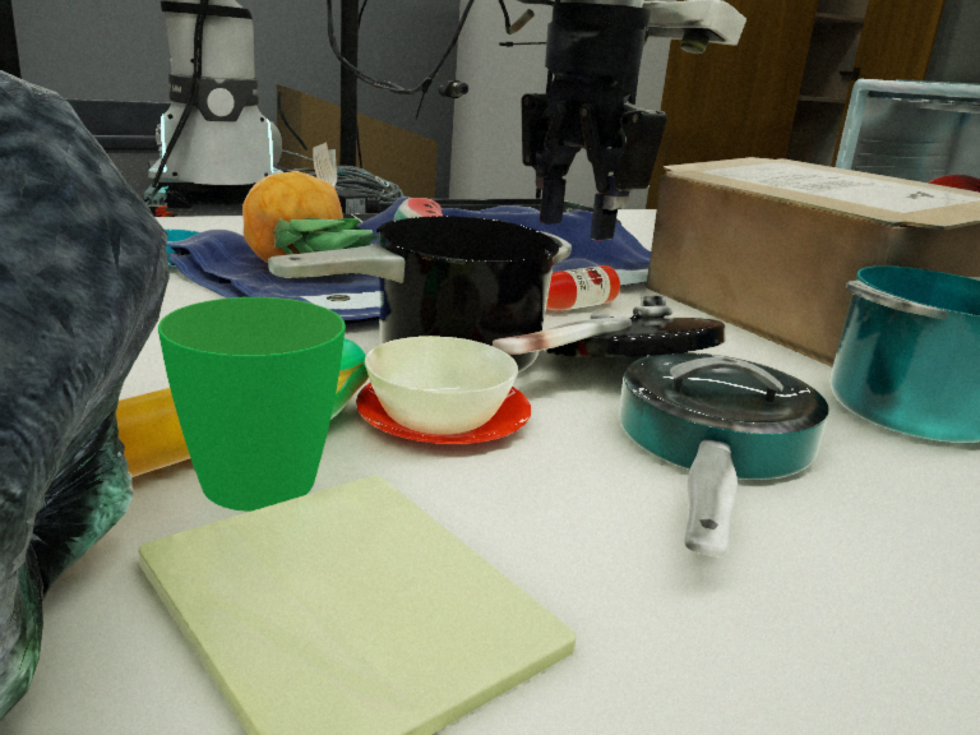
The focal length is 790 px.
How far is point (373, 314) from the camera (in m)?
0.581
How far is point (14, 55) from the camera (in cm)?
117.9
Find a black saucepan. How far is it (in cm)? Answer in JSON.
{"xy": [497, 289], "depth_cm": 47.7}
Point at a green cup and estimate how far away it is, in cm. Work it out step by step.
Position in the image: (252, 356)
Edge pixels: (177, 416), (337, 384)
Span in pixels = √((337 − 177)² + (416 − 384)²) = 163 px
Real span ≈ 6.7 cm
Depth = focal length × real span ÷ span in pixels = 790 × 6.7 ÷ 163 = 32.5 cm
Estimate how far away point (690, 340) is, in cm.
49.0
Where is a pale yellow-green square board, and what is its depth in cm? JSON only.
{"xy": [403, 600], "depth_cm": 28.9}
